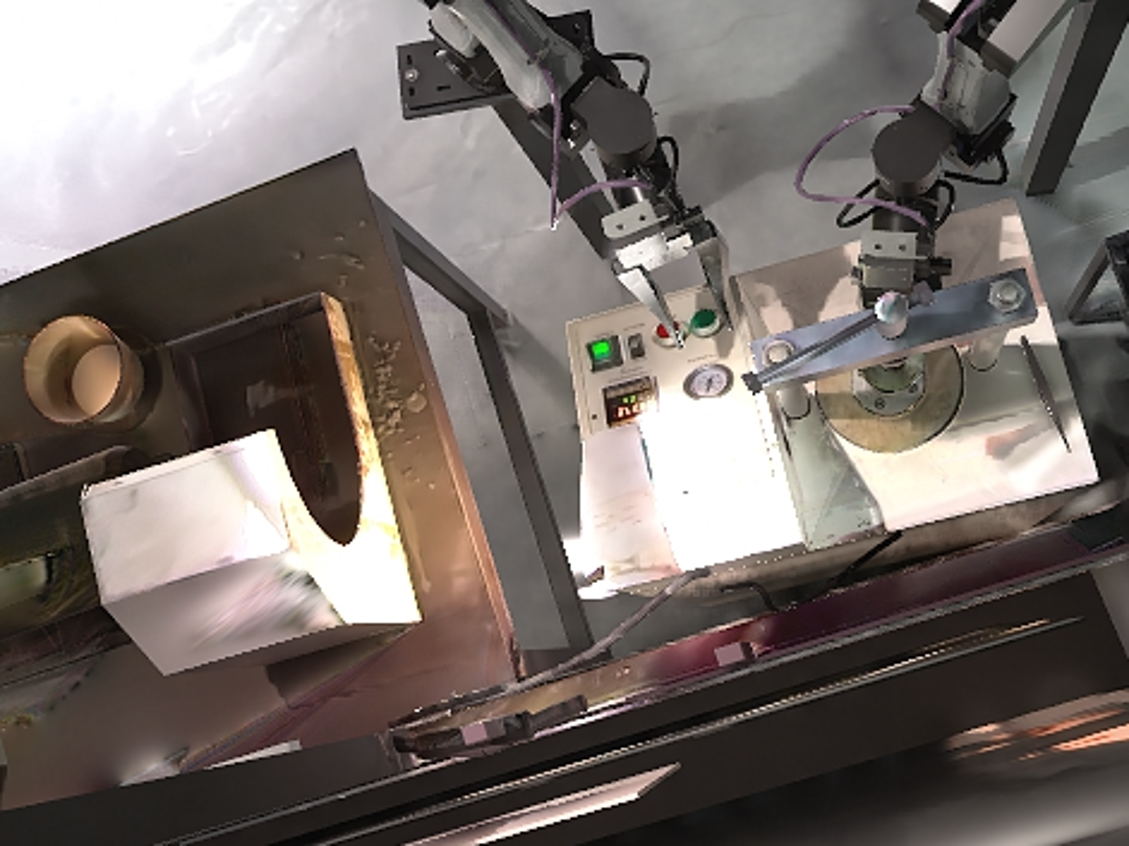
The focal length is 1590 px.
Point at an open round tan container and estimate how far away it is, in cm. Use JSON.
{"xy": [73, 367], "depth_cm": 181.4}
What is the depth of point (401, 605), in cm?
163.3
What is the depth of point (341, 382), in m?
1.671
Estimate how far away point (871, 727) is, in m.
3.128
